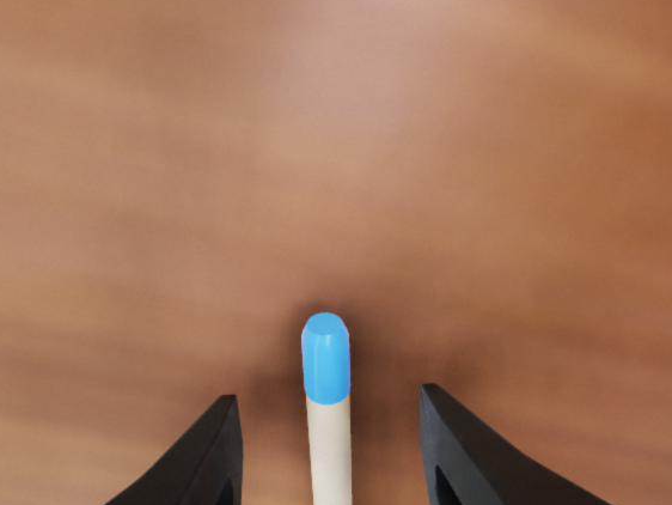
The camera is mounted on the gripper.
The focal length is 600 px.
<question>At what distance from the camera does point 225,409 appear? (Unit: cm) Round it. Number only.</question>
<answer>10</answer>
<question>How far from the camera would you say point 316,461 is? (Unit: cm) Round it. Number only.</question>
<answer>11</answer>
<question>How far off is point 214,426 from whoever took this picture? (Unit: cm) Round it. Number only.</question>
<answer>9</answer>
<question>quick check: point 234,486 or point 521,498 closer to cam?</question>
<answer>point 521,498</answer>
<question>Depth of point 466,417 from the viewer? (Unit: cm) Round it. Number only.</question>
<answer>9</answer>
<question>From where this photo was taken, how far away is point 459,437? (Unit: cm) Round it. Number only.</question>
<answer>9</answer>
